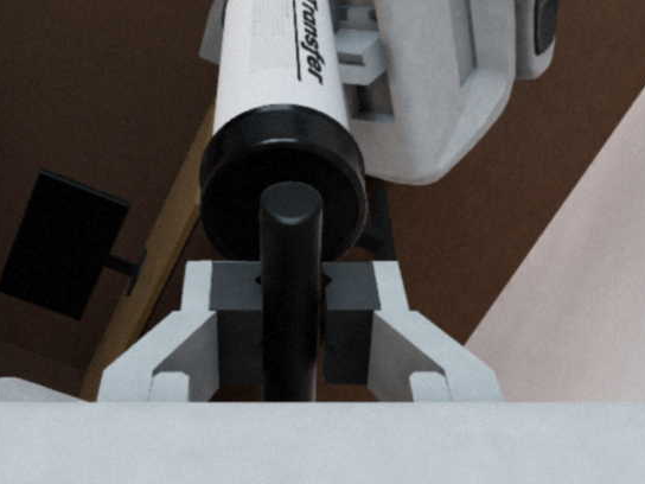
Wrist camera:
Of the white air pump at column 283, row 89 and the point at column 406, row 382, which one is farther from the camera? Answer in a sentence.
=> Between the point at column 406, row 382 and the white air pump at column 283, row 89, the object deeper in the scene is the white air pump at column 283, row 89.
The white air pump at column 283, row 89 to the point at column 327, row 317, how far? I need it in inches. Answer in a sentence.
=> The actual distance between the white air pump at column 283, row 89 and the point at column 327, row 317 is close to 2.8 in.
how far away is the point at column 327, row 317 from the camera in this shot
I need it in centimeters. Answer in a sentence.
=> Along the camera's viewing axis, the point at column 327, row 317 is 15.9 cm out.
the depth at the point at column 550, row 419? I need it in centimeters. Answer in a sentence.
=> The depth of the point at column 550, row 419 is 12.6 cm.
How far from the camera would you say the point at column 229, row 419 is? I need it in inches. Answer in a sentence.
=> From the viewpoint of this photo, the point at column 229, row 419 is 4.8 in away.
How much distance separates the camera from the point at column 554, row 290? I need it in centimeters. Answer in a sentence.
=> The point at column 554, row 290 sits 56.4 cm from the camera.
